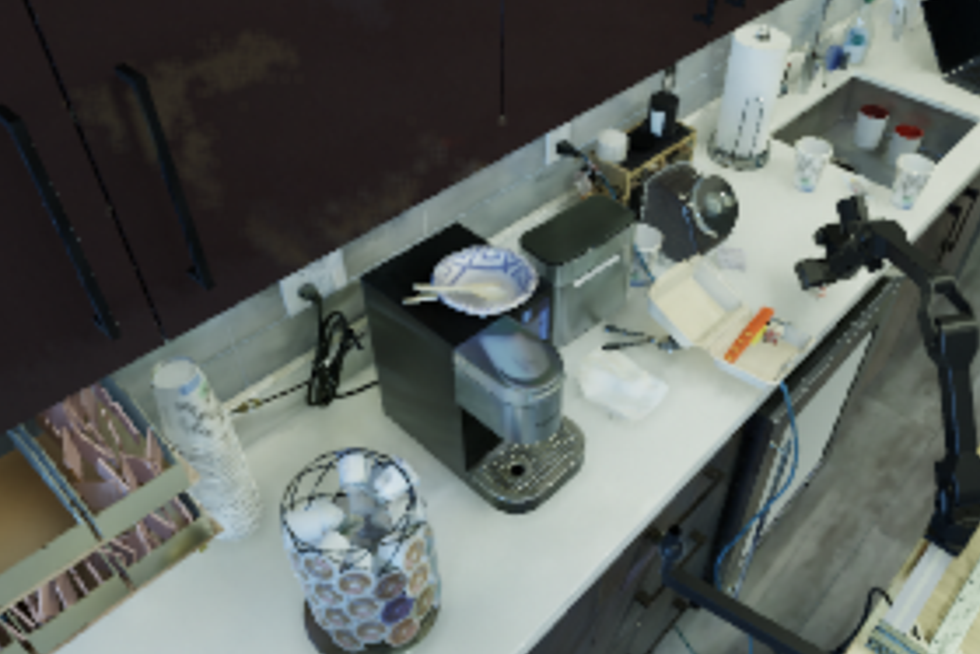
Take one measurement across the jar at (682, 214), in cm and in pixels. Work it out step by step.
Real span: about 20.5 cm
Edges: (662, 168), (700, 254)
Span in the image = sqrt((700 - 662)^2 + (254 - 168)^2) = 94 px
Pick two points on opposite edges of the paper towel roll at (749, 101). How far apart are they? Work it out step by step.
Real span: about 31.6 cm
Edges: (739, 153), (764, 25)
Span in the image = sqrt((764 - 739)^2 + (153 - 25)^2) = 130 px
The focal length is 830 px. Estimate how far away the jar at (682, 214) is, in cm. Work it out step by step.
Depth = focal length * real span / span in the image = 830 * 20.5 / 94 = 181.0 cm
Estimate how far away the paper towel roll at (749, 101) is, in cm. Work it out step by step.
Depth = focal length * real span / span in the image = 830 * 31.6 / 130 = 201.8 cm
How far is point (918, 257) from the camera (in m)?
1.439
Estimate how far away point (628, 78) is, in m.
1.210
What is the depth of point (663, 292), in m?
1.659
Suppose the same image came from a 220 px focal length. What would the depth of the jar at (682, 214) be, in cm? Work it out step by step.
Depth = focal length * real span / span in the image = 220 * 20.5 / 94 = 48.0 cm
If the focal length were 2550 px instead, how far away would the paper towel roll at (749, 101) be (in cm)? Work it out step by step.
Depth = focal length * real span / span in the image = 2550 * 31.6 / 130 = 619.8 cm
